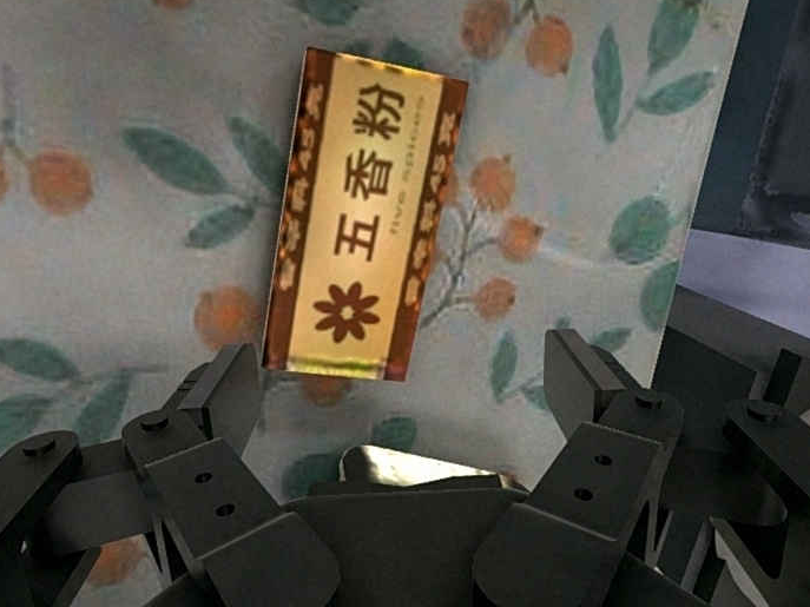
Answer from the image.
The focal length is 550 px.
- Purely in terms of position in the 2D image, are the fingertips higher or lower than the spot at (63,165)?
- lower
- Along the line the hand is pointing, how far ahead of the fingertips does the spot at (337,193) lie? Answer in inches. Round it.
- 2 in
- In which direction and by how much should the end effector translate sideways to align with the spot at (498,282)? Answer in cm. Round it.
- 4 cm to the right
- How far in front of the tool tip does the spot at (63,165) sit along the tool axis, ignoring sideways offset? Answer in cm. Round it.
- 6 cm
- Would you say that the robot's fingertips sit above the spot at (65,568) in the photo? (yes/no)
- yes
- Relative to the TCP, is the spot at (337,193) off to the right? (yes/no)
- no
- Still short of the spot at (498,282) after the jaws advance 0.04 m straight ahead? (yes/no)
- yes
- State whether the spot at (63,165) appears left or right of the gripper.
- left
